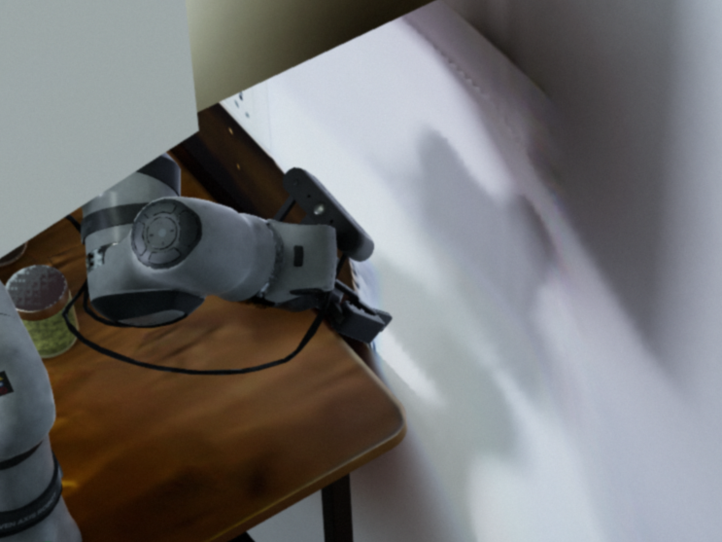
pixel column 325, row 287 z-depth - 2.56 metres
pixel column 12, row 319 depth (from camera) - 2.69 metres
pixel column 325, row 287 to pixel column 243, row 223 straight line - 0.11 metres
sensor-to-pixel column 369, row 319 distance - 2.66 metres
Euclidean distance pixel column 369, row 321 to pixel column 354, row 244 - 0.11 metres
